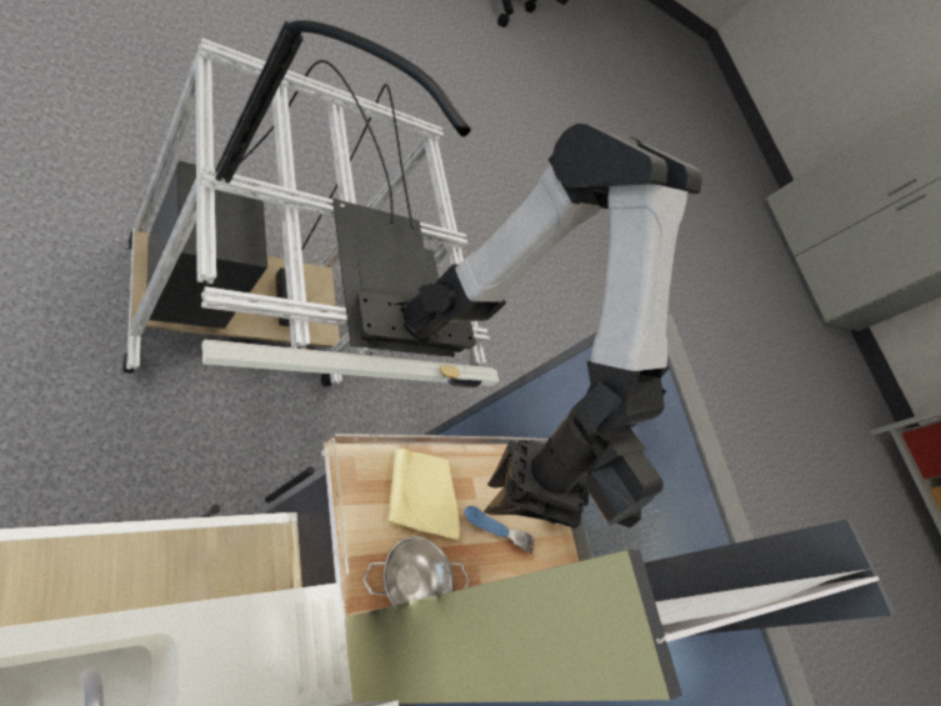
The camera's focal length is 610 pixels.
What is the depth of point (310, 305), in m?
0.849
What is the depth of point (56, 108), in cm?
143.1
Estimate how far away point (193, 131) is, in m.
1.624
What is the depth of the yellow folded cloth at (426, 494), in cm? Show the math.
Physical span ≈ 10.2 cm
Edges: (423, 530), (431, 456)
Apparent span = √((431 - 423)² + (530 - 456)²) = 74 px
Depth = focal length × physical span / apparent span = 610 × 10.2 / 74 = 84.1 cm
